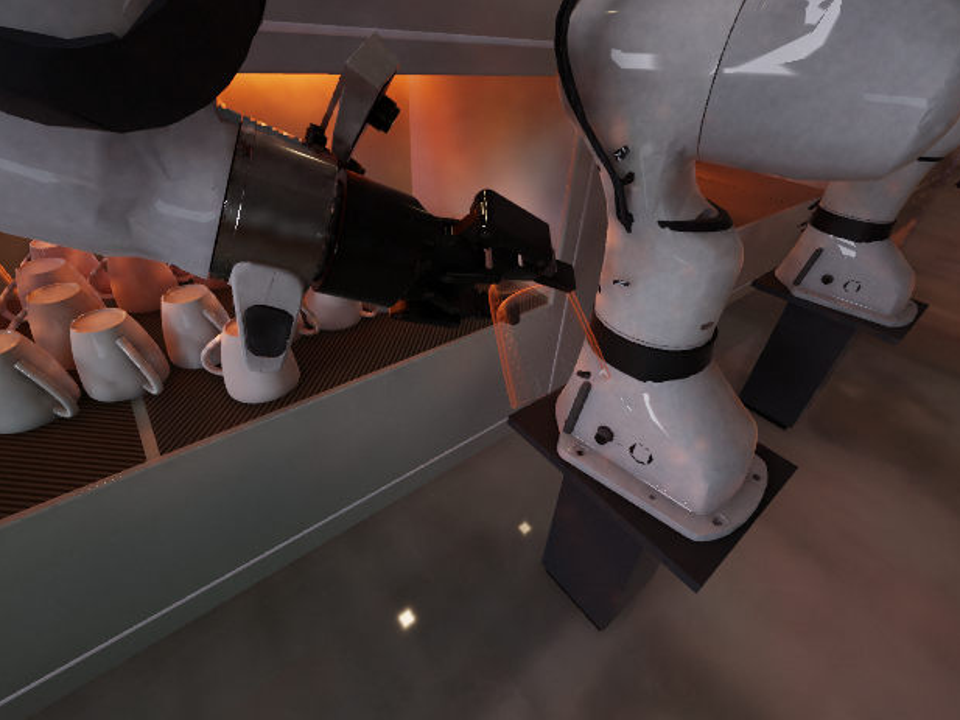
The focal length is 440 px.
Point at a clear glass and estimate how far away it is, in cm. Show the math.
Location: (528, 328)
Endpoints: (498, 347), (588, 324)
Apparent size = √((588 - 498)² + (347 - 324)²) = 93 px
Real size ≈ 6.7 cm
Depth = focal length × real size / apparent size = 440 × 6.7 / 93 = 31.7 cm
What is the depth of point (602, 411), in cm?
42.4
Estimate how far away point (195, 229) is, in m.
0.202
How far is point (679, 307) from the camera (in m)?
0.355
